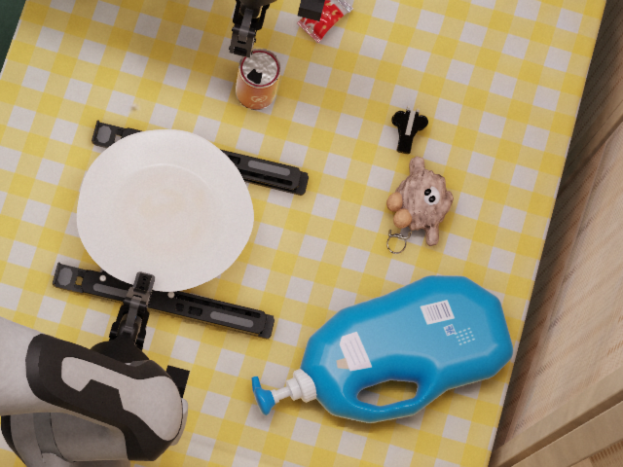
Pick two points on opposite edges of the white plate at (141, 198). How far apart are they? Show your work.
Actual size ≈ 20.7 cm
Opposite edges: (80, 187), (250, 231)
Size in pixels = √((250 - 80)² + (231 - 187)²) = 176 px
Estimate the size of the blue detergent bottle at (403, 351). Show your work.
Actual size ≈ 23.9 cm
Opposite edges: (315, 386), (503, 313)
Size in pixels = √((503 - 315)² + (386 - 313)²) = 202 px
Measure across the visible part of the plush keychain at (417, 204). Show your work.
Actual size ≈ 10.5 cm
Opposite edges: (401, 251), (430, 170)
Size in pixels = √((430 - 401)² + (251 - 170)²) = 86 px
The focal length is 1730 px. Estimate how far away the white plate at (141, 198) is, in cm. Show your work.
Distance = focal length · actual size / size in pixels = 1730 · 20.7 / 176 = 203.5 cm
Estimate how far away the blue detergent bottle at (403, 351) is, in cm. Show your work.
Distance = focal length · actual size / size in pixels = 1730 · 23.9 / 202 = 204.7 cm
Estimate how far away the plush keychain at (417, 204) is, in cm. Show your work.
Distance = focal length · actual size / size in pixels = 1730 · 10.5 / 86 = 211.2 cm
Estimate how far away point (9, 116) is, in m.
2.121
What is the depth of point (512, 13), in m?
2.194
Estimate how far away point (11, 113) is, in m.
2.122
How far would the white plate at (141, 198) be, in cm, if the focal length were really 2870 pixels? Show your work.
Distance = focal length · actual size / size in pixels = 2870 · 20.7 / 176 = 337.6 cm
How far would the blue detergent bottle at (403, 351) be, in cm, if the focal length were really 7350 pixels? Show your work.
Distance = focal length · actual size / size in pixels = 7350 · 23.9 / 202 = 869.6 cm
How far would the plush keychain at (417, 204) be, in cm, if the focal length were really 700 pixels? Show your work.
Distance = focal length · actual size / size in pixels = 700 · 10.5 / 86 = 85.5 cm
